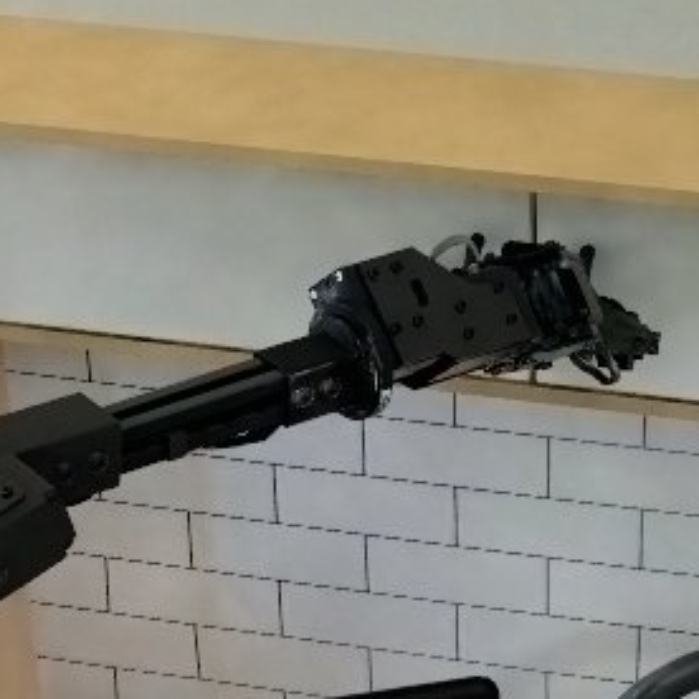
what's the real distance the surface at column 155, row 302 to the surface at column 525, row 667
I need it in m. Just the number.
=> 0.30
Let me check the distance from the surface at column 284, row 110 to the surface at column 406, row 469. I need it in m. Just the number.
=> 0.25
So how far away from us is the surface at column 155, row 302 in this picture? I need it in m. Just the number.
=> 1.50
